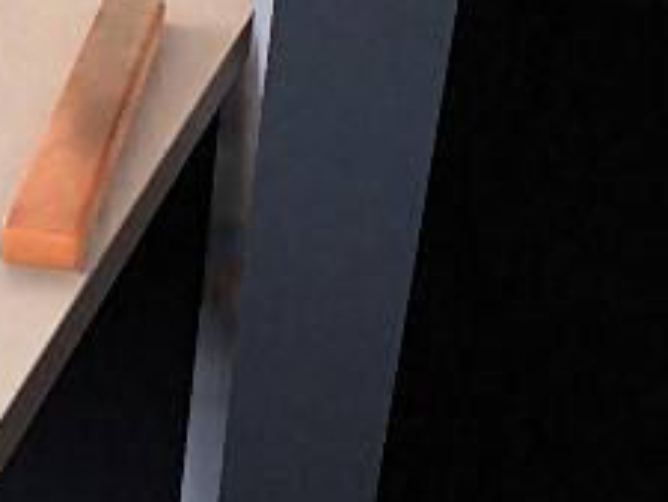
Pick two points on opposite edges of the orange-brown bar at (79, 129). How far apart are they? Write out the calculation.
Real size ≈ 2.2 cm
Edges: (51, 119), (121, 144)
Size in pixels = √((121 − 51)² + (144 − 119)²) = 74 px
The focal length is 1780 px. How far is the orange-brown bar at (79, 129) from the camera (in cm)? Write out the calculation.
Depth = focal length × real size ÷ size in pixels = 1780 × 2.2 ÷ 74 = 52.9 cm
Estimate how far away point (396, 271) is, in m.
0.70
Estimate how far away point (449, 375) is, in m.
0.96
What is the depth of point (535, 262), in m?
0.92
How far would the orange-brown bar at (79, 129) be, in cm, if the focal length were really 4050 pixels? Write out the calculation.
Depth = focal length × real size ÷ size in pixels = 4050 × 2.2 ÷ 74 = 120.4 cm
